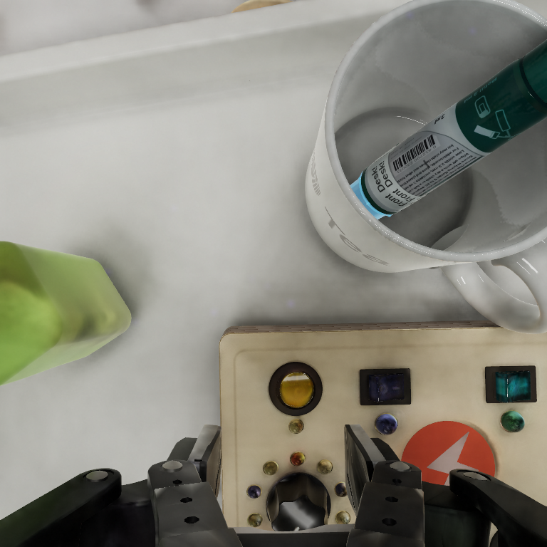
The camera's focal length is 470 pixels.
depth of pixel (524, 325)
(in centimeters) 17.9 centimeters.
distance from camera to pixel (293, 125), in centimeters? 23.4 centimeters.
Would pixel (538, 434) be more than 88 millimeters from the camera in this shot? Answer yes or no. Yes.
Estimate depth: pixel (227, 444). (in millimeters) 201 millimeters.
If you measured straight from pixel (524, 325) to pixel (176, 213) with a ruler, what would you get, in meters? 0.162 meters.
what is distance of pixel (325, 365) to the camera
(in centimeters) 20.2 centimeters.
